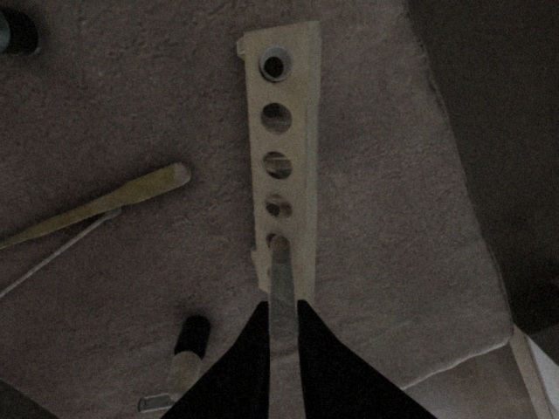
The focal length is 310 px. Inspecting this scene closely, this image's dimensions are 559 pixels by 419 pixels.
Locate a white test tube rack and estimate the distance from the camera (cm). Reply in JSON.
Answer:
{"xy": [292, 133], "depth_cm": 13.1}

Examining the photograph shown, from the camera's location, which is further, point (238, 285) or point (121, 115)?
point (238, 285)

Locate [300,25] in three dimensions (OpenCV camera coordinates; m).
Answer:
(0.008, -0.068, 0.113)

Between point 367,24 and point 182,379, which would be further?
point 182,379

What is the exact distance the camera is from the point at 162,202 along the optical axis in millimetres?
200

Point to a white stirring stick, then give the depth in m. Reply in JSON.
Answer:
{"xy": [113, 211], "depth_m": 0.198}

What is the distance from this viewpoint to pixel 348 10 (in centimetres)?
16.2

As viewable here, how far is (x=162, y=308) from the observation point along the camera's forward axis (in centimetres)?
23.4

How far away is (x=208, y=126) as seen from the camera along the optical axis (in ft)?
0.599

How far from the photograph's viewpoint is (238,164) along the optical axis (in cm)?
19.2

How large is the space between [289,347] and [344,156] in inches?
6.45

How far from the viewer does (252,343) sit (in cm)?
7.8

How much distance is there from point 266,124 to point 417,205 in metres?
0.115

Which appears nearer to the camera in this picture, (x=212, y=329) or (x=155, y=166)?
(x=155, y=166)

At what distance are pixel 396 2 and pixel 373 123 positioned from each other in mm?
62

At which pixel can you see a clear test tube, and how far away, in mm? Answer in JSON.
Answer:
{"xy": [280, 298], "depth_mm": 114}

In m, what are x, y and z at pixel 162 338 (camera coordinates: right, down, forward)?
(-0.094, 0.103, 0.245)

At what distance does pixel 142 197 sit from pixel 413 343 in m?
0.241

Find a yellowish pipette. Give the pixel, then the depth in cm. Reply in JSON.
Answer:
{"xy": [155, 186], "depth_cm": 18.0}

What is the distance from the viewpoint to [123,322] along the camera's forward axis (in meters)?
0.238

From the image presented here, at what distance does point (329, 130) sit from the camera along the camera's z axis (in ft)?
0.611
